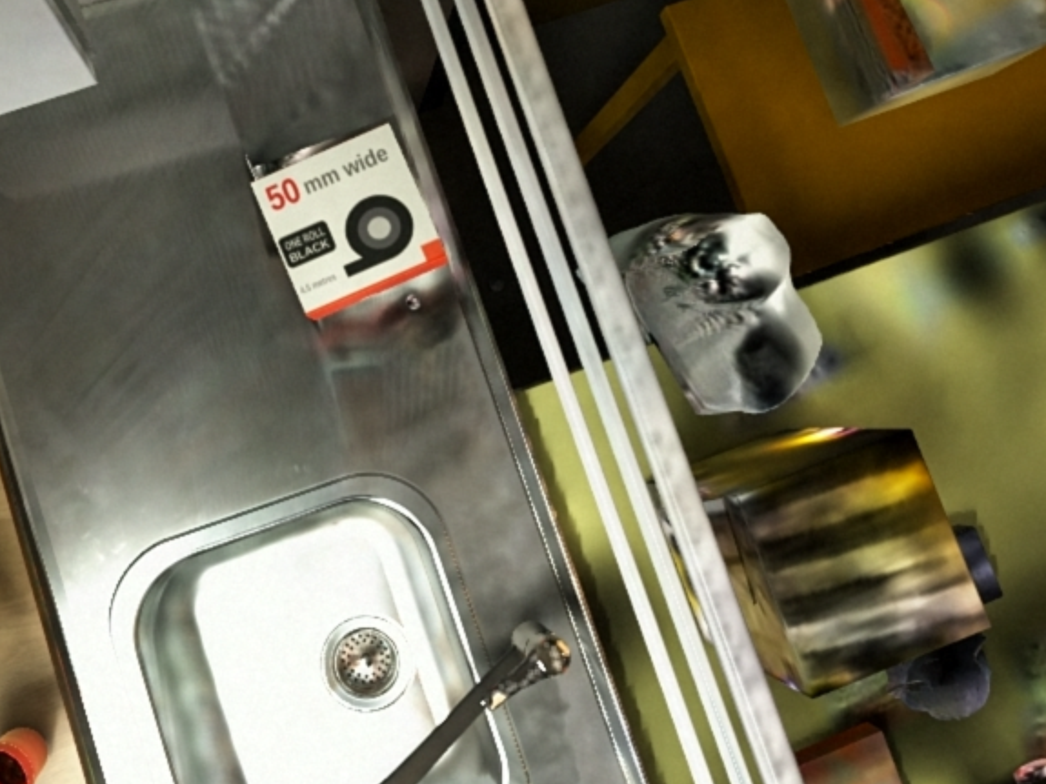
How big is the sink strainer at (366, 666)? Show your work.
True span ~ 8.3 cm
Opposite edges: (366, 627), (366, 696)
Span in the image = 696 - 627 = 69 px
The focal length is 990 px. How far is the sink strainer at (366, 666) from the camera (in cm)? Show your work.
Distance from the camera = focal length * true span / span in the image = 990 * 8.3 / 69 = 119.1 cm
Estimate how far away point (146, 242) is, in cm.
114.2
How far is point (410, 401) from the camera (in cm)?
114.1
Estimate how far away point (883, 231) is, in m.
1.377
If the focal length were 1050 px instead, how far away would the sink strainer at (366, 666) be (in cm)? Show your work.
Distance from the camera = focal length * true span / span in the image = 1050 * 8.3 / 69 = 126.3 cm
